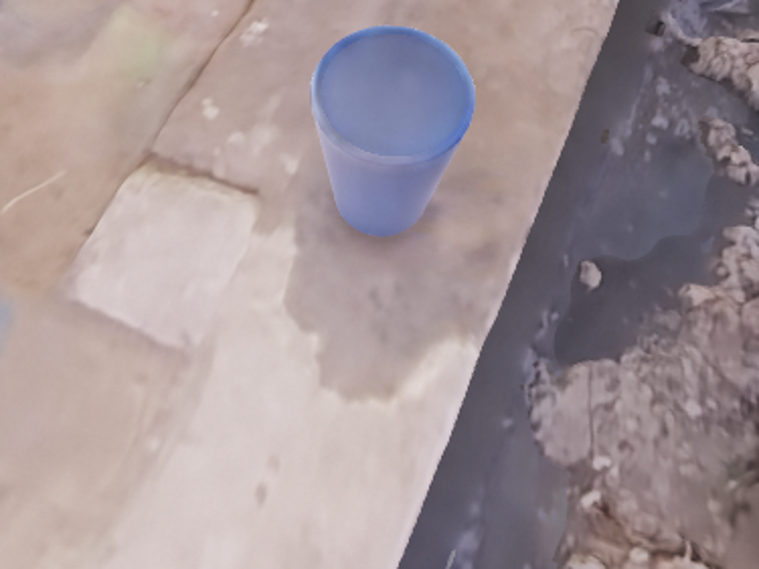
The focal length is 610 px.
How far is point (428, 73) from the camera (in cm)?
28.3
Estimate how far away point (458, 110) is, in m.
0.276
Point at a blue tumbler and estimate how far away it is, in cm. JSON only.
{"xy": [422, 106], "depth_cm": 27.6}
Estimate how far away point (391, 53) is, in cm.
28.6
